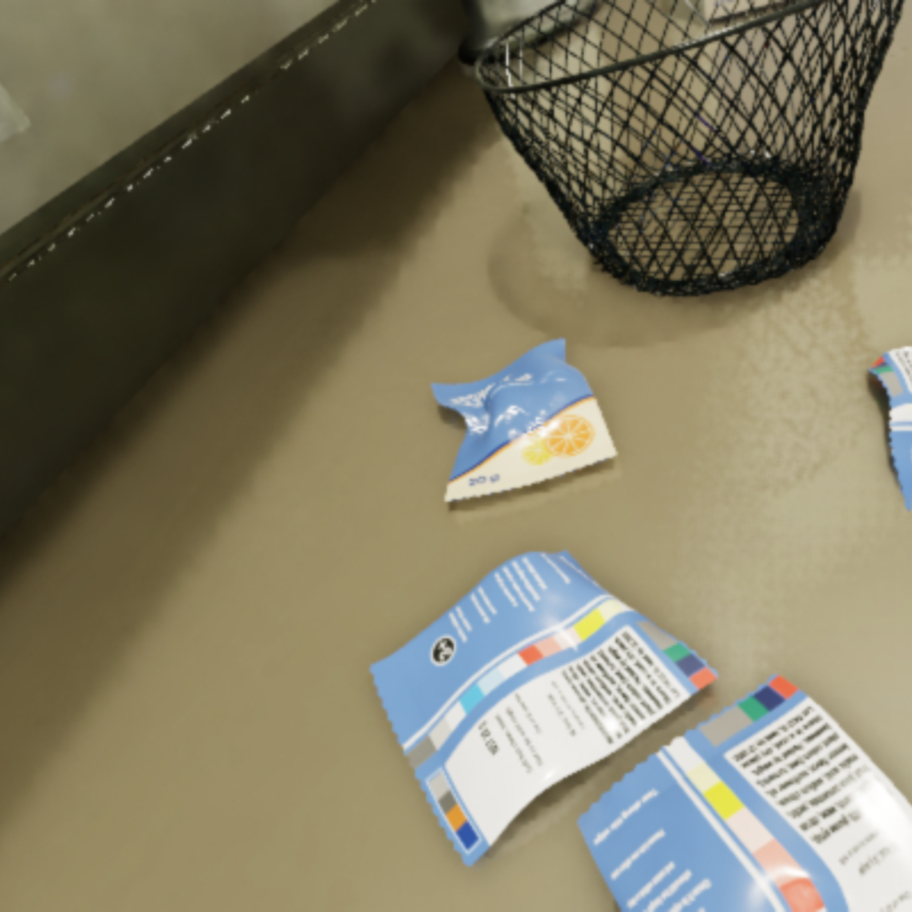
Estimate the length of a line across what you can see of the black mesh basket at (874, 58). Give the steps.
Actual size ≈ 14.4 cm
Opposite edges: (513, 148), (861, 148)
Apparent size = 861 − 513 = 348 px
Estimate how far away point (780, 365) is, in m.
0.26
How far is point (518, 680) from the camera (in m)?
0.19
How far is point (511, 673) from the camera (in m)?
0.19
